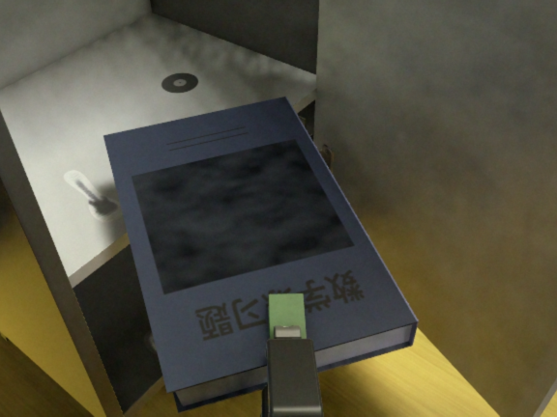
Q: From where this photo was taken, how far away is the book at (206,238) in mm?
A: The depth is 434 millimeters.
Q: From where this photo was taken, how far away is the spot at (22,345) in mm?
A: The depth is 644 millimeters.
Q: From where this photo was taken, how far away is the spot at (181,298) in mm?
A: The depth is 401 millimeters.
